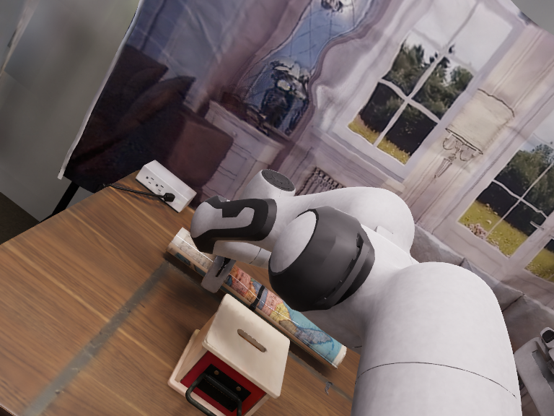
the light wooden box at (224, 331) depth: 76.8 cm
dist the white power outlet box at (164, 180) to the light wooden box at (224, 331): 52.1 cm
camera proximity the point at (181, 333) vs the white power outlet box at (164, 180): the point at (181, 333)
depth at the point at (48, 338): 68.4 cm
sensor-to-point at (418, 32) distance: 102.9 cm
the point at (314, 326) distance from lens: 103.8 cm
farther object (the point at (366, 331) | the point at (457, 35)): the point at (457, 35)
